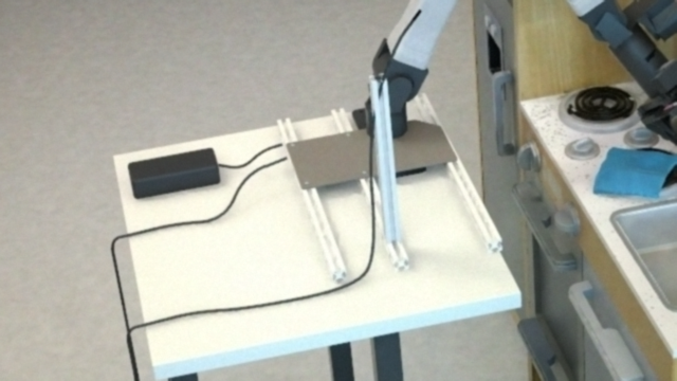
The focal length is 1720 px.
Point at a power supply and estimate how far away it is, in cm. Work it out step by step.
Pixel: (181, 164)
Opposite edges: (130, 181), (217, 165)
Size in the image = √((217 − 130)² + (181 − 165)²) = 88 px
True size ≈ 12.9 cm
Depth = focal length × true size / size in the image = 1720 × 12.9 / 88 = 252.1 cm
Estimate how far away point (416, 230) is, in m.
2.386
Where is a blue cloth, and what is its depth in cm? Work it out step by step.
Pixel: (623, 163)
Opposite edges: (598, 170), (668, 174)
Size in the image = √((668 − 598)² + (174 − 170)²) = 70 px
True size ≈ 10.4 cm
Depth = focal length × true size / size in the image = 1720 × 10.4 / 70 = 255.5 cm
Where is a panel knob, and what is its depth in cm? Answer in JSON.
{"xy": [566, 216], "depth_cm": 260.1}
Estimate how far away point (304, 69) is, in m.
4.227
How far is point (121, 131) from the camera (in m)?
4.051
